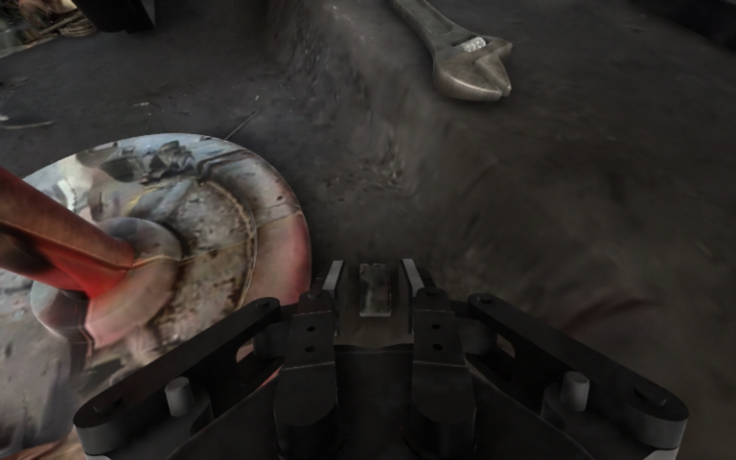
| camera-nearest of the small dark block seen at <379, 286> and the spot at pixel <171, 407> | The spot at pixel <171, 407> |
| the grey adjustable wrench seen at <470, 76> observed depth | 159 millimeters |
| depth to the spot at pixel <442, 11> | 226 millimeters |
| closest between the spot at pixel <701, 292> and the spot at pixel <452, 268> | The spot at pixel <701, 292> |
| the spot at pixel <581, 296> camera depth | 124 millimeters |
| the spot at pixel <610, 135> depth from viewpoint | 152 millimeters |
